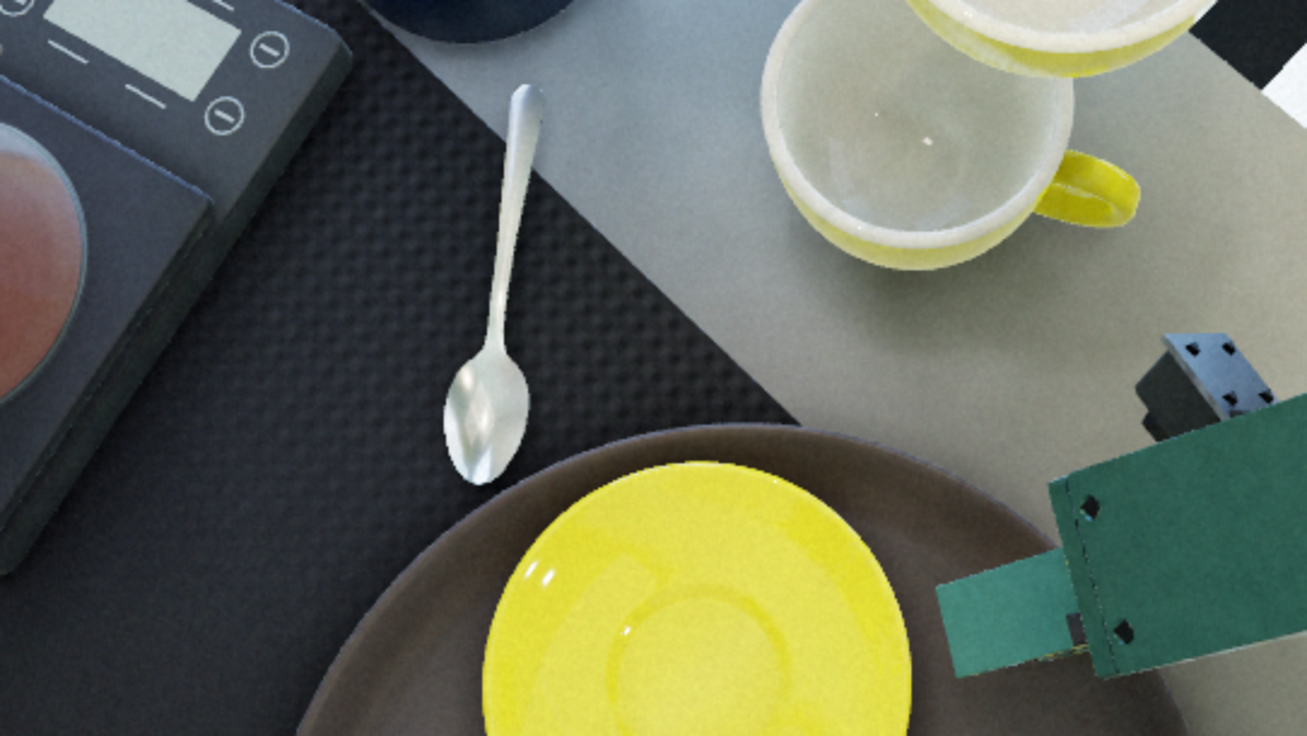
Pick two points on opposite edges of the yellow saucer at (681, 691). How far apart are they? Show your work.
True size: about 12.4 cm
Opposite edges: (487, 641), (908, 641)
Size in pixels = 908 - 487 = 421 px
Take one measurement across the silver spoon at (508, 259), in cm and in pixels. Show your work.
True size: about 13.4 cm
Opposite edges: (476, 484), (533, 84)
Size in pixels = sqrt((533 - 476)^2 + (484 - 84)^2) = 404 px
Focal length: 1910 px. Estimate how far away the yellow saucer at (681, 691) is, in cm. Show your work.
Depth = focal length * true size / size in pixels = 1910 * 12.4 / 421 = 56.3 cm
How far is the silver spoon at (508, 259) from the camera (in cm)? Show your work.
Depth = focal length * true size / size in pixels = 1910 * 13.4 / 404 = 63.4 cm
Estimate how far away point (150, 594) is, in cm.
59.3
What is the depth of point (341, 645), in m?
0.586
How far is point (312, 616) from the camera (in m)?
0.589
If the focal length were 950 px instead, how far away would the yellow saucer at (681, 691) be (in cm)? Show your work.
Depth = focal length * true size / size in pixels = 950 * 12.4 / 421 = 28.0 cm
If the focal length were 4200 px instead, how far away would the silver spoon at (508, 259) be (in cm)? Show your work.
Depth = focal length * true size / size in pixels = 4200 * 13.4 / 404 = 139.3 cm
